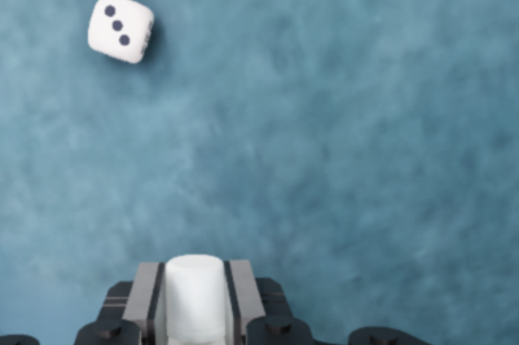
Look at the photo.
<question>How far across, left or right, is the white die from the jaws?</question>
<answer>2.8 centimetres to the left</answer>
<question>Give the along-axis distance from the fingertip plane to the white die.</question>
<answer>approx. 5.7 centimetres</answer>
